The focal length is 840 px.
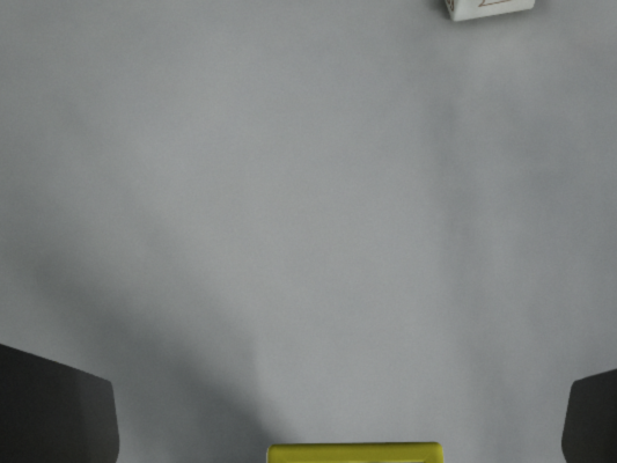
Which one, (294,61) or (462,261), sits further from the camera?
(294,61)

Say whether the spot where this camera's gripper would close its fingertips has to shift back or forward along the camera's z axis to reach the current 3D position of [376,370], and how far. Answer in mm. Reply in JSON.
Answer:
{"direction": "forward", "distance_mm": 126}

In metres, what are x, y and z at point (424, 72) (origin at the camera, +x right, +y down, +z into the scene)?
(0.039, -0.054, 0.285)

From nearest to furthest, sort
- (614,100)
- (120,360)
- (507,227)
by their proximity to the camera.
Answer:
(120,360) < (507,227) < (614,100)

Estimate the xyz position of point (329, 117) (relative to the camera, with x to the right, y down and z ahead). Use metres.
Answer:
(0.007, -0.038, 0.277)

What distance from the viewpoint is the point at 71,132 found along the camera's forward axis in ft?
0.895

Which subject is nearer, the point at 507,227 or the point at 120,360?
the point at 120,360

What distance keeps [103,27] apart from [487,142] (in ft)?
0.453

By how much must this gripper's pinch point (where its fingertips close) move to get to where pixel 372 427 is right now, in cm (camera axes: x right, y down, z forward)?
(1.3, 3.0, 11.9)

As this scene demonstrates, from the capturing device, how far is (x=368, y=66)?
0.286 m

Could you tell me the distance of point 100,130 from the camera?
0.273m

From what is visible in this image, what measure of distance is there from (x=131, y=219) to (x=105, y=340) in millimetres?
40

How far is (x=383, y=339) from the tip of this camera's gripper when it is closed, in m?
0.131

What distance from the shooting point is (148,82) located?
28.2 centimetres

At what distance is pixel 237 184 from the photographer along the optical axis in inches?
10.45

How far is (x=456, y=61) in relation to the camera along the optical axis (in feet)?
0.942

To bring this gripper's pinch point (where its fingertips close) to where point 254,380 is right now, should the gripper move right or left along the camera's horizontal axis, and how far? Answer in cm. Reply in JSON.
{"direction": "left", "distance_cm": 2.0}

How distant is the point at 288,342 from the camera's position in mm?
243

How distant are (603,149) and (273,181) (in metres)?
0.108

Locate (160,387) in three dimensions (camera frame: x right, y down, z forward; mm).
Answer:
(-42, 44, 237)

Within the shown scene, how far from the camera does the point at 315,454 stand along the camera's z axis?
0.458 ft

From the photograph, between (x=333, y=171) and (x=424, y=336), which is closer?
(x=424, y=336)

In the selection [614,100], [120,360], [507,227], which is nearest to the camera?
[120,360]

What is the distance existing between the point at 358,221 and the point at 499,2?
0.312 feet

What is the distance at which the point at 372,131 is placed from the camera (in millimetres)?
275

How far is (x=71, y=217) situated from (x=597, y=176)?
167mm
